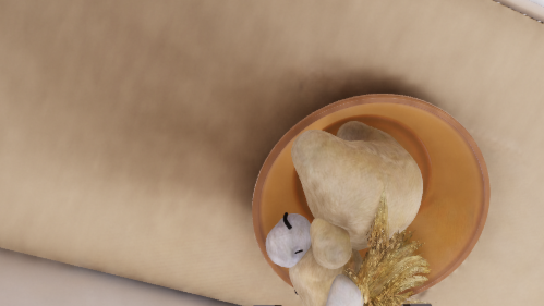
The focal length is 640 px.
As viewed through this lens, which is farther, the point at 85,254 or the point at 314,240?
the point at 85,254

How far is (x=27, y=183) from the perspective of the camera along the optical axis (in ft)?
0.756

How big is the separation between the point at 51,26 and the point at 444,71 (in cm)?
12.9

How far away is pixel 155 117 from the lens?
0.734ft

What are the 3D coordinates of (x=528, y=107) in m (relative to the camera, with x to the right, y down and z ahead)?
(0.093, -0.017, 0.224)

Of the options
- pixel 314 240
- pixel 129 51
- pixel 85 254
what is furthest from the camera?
pixel 85 254

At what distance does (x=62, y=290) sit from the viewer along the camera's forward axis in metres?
0.230

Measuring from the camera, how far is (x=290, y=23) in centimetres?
21.3

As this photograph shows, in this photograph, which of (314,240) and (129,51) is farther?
(129,51)

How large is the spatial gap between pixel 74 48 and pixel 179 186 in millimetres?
58

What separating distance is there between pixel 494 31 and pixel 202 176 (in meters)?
0.114

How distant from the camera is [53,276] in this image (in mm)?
235

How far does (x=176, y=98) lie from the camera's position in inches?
8.73

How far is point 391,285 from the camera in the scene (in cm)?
20.1

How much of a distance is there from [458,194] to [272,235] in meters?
0.068

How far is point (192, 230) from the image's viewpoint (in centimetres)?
24.0

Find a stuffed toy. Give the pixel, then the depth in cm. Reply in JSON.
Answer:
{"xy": [365, 182], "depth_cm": 18.1}

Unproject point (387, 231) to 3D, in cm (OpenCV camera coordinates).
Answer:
(3.6, 2.4, 19.5)
